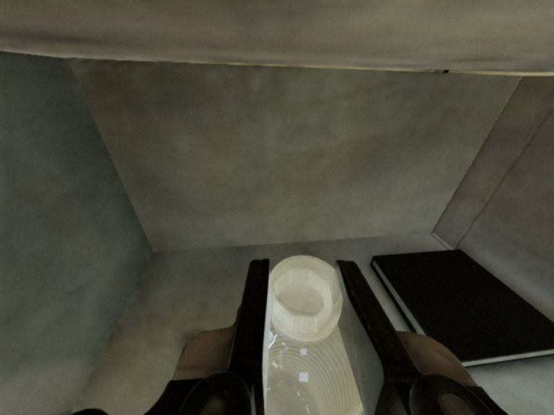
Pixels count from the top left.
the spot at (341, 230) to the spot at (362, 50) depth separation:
0.266 metres.
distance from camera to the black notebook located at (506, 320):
0.237 metres.
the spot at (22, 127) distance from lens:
0.157 metres.
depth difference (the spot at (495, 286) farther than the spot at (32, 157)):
0.115 metres.
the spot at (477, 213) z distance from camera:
0.338 metres.
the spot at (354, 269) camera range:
0.067 metres.
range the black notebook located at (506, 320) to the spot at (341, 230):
0.228 metres.
